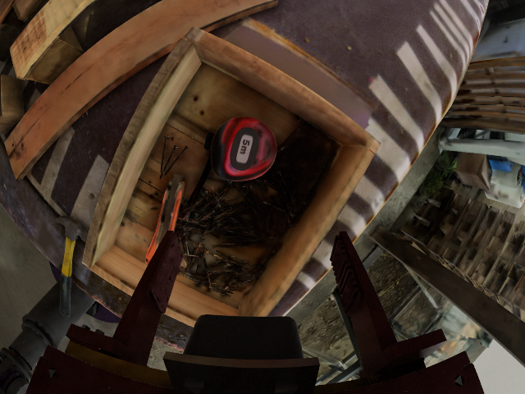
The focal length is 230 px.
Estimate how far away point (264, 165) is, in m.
0.251
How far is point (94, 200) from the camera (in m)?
0.308
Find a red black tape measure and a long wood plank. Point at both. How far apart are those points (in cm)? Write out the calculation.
Red black tape measure: at (241, 157), depth ~ 24.5 cm
Long wood plank: at (102, 70), depth ~ 24.7 cm
Offset across the image ~ 25.8 cm
Depth offset = 24.7 - 24.5 = 0.2 cm
Total distance = sqrt(offset across the image**2 + depth offset**2) = sqrt(25.8**2 + 0.2**2) = 25.8 cm
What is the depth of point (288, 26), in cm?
28.2
